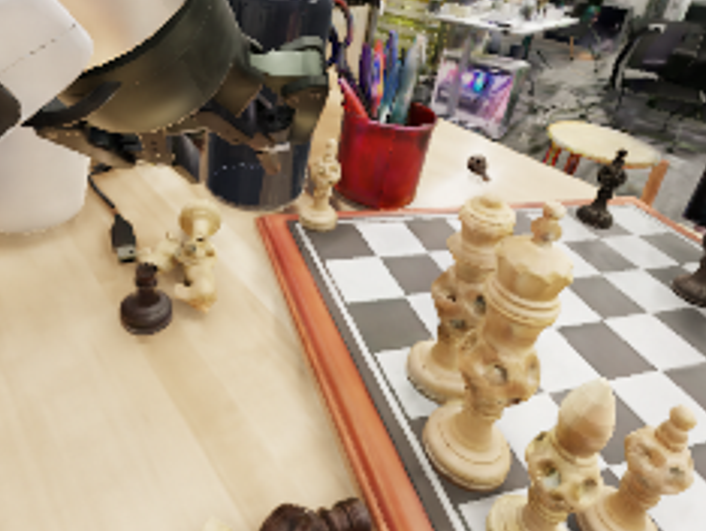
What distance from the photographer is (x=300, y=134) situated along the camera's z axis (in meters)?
0.249

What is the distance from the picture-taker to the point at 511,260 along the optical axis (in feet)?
0.640

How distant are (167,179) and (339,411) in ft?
0.879

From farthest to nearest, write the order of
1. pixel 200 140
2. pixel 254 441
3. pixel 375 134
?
pixel 200 140 > pixel 375 134 > pixel 254 441

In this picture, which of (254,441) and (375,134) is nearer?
(254,441)

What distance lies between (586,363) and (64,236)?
0.338m

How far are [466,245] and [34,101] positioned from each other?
0.178m

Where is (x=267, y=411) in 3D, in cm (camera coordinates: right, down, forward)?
(-4.6, 6.6, 27.8)

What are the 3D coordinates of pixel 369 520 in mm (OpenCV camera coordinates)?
(3, 93, 233)

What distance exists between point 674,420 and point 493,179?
37.6 centimetres

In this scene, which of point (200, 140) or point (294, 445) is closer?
point (294, 445)

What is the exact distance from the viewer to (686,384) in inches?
12.91

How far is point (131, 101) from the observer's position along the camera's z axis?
0.155 m

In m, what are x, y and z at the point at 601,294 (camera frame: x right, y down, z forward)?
(0.163, 0.010, 0.383)

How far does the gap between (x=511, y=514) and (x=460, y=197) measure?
1.060 ft

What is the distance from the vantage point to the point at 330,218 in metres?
0.374

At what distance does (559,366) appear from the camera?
31.8 cm

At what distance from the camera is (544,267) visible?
0.191 meters

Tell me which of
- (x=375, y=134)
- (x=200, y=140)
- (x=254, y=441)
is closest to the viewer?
(x=254, y=441)

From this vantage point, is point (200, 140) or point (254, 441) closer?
point (254, 441)

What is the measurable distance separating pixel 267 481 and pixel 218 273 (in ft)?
0.470

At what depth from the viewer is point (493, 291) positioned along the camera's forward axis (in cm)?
20.5

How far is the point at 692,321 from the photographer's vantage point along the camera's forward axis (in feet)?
1.241
